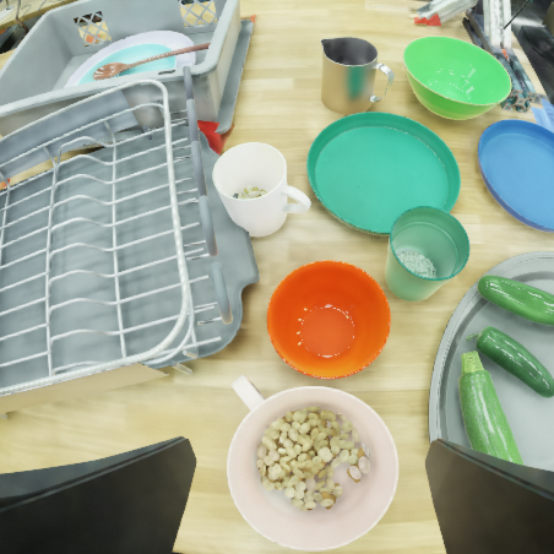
Q: The green plate at x=363, y=190, relative to the gripper: left side or right side?
A: Right
Q: what's the forward distance to the long green vegetable at x=473, y=392 from the fingertips along the gripper's pointing direction
A: About 17.5 centimeters
Q: Say whether I should move up or down, in my camera's view, to point at the pink bowl at x=288, y=526.
A: Down
Q: How far is the point at x=94, y=457 from where the picture was taken?
A: About 33.9 centimeters
